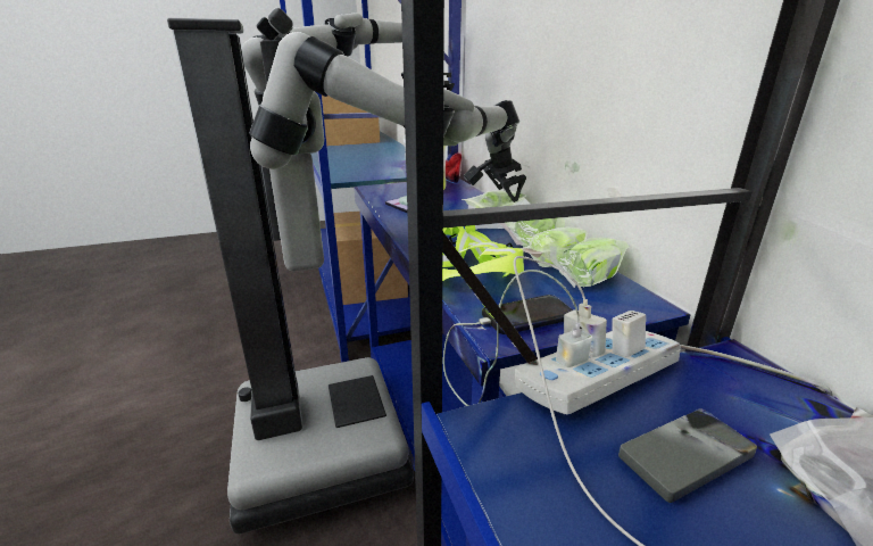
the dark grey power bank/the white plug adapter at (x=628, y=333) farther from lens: The white plug adapter.
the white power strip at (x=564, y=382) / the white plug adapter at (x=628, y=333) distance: 0.124 metres.
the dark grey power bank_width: 0.077 metres.
